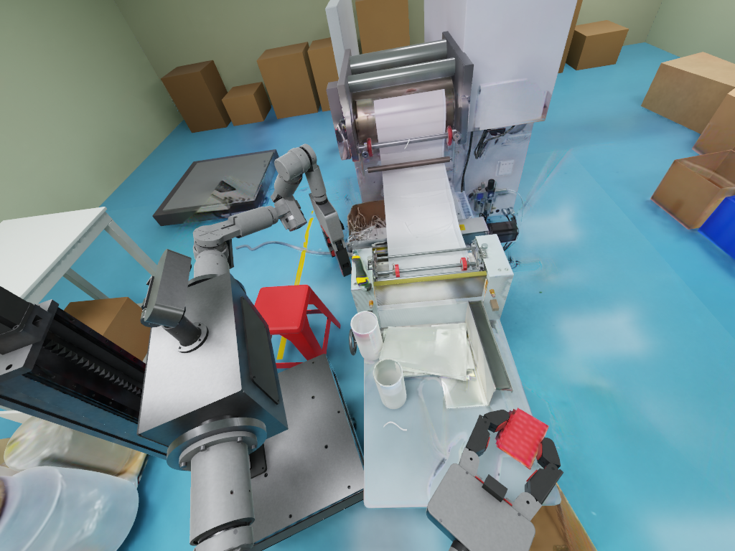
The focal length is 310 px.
What's the camera-distance offset of the red plastic stool at pixel (294,325) beyond the red block at pixel (517,442)?
Options: 30.6 centimeters | 140.1 centimeters | 14.3 centimeters | 65.5 centimeters
Answer: 65.5 centimeters
depth of the surface at (47,459)
Options: 217.3 centimeters | 115.1 centimeters
Answer: 115.1 centimeters
Distance of the white tube at pixel (368,329) from the lens?
Options: 73.8 centimeters | 109.2 centimeters
Answer: 109.2 centimeters
The surface at (298,425) — depth?
Options: 114.1 centimeters | 73.9 centimeters
Answer: 114.1 centimeters
Identify the one closer to the camera: the surface at (304,491) or the surface at (280,297).
Options: the surface at (280,297) | the surface at (304,491)
Answer: the surface at (304,491)
Depth to the surface at (60,443), please.
Options: 117.6 centimeters | 240.0 centimeters
Answer: 117.6 centimeters
